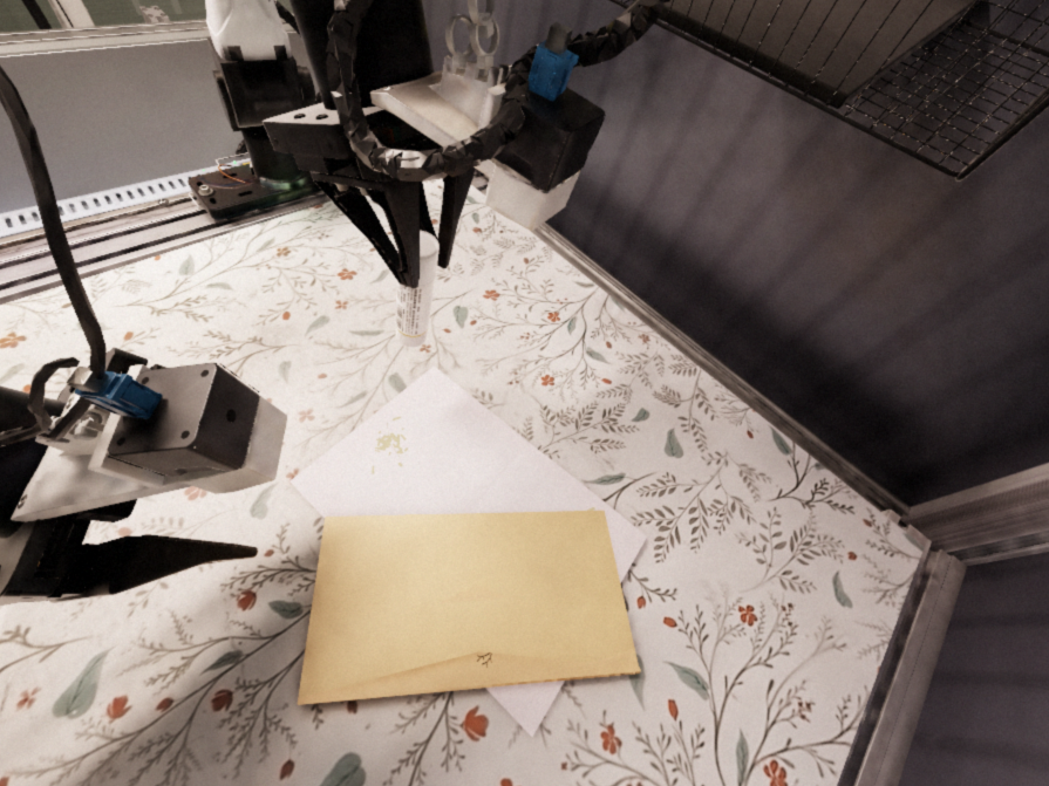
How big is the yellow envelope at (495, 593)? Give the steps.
Physical size ~ 22.1 cm
Endpoints: (310, 611), (619, 582)
Size in the image = sqrt((619 - 310)**2 + (611 - 582)**2) = 310 px
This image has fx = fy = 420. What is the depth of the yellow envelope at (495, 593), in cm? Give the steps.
Distance from the camera = focal length * physical size / size in the image = 420 * 22.1 / 310 = 29.9 cm
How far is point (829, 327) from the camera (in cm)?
43.0
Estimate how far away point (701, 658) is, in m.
0.305
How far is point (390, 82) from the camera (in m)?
0.188
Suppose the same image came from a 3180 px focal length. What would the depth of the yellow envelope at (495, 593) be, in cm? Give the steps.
Distance from the camera = focal length * physical size / size in the image = 3180 * 22.1 / 310 = 226.7 cm
